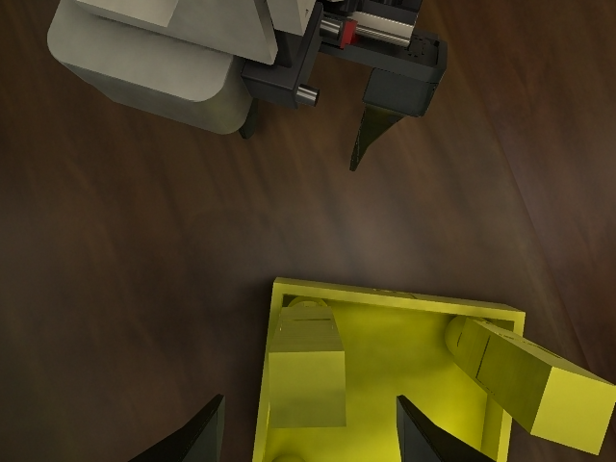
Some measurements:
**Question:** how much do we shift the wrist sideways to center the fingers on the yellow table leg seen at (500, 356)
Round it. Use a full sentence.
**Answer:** The left-right offset of the yellow table leg seen at (500, 356) with respect to the end effector is 4 in to the right.

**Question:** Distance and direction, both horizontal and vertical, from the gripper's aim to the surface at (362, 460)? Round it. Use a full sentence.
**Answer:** The alignment correction needed for the surface at (362, 460) in the gripper frame is 1 in to the right and 3 in down.

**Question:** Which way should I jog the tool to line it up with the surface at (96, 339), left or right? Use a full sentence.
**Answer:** The side of the gripper that the surface at (96, 339) is on is the left.

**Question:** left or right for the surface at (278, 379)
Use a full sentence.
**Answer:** From the hand's current position, the surface at (278, 379) is to the left.

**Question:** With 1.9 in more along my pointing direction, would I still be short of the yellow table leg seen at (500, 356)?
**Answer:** yes

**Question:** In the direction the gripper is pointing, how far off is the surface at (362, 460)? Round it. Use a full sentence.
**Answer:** Along the tool axis, the surface at (362, 460) sits beyond the tool tip by 6 in.

